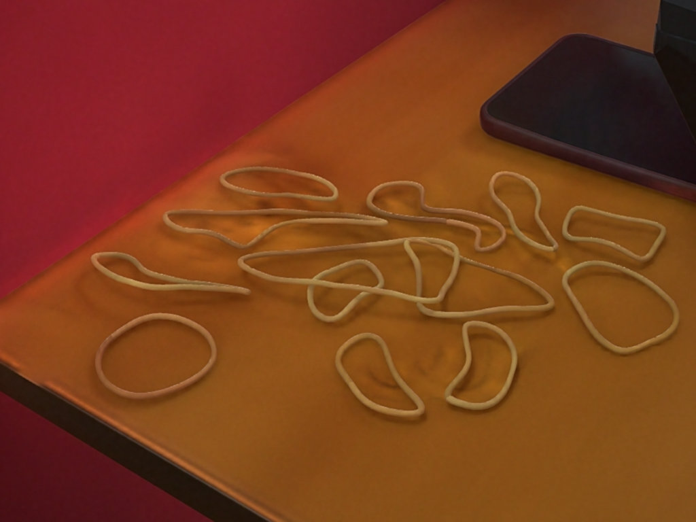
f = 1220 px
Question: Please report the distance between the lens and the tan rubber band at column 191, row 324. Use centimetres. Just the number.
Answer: 37.9

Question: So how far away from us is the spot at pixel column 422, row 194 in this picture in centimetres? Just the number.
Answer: 42.6

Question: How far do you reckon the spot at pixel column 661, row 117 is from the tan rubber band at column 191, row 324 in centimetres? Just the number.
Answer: 19.3

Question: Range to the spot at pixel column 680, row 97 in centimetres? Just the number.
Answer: 36.2

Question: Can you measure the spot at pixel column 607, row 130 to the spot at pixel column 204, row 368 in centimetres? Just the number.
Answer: 17.8

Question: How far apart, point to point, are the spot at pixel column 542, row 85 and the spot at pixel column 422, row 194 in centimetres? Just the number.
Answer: 7.9

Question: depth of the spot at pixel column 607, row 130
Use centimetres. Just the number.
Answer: 44.5

